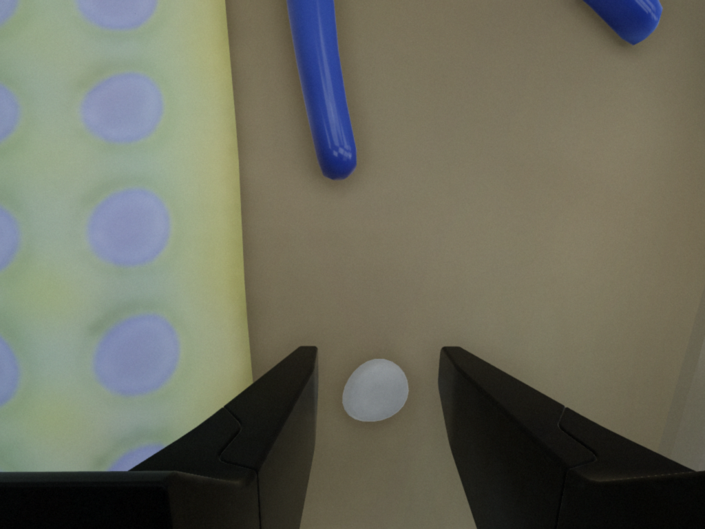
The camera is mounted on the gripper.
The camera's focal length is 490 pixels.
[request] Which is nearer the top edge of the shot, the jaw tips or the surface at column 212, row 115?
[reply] The surface at column 212, row 115 is closer to the top edge than the jaw tips.
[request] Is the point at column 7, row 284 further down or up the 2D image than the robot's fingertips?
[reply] The point at column 7, row 284 is further up in the 2D image.
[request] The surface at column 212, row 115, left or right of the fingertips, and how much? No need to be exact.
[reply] Maybe 4 centimetres to the left.
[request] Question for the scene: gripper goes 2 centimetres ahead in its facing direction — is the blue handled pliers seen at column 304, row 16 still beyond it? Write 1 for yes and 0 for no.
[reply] 1
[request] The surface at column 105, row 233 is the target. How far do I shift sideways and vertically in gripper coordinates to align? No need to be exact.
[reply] Go 6 centimetres to the left and 3 centimetres up.
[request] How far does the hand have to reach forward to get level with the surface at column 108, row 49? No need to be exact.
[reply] 3 centimetres.
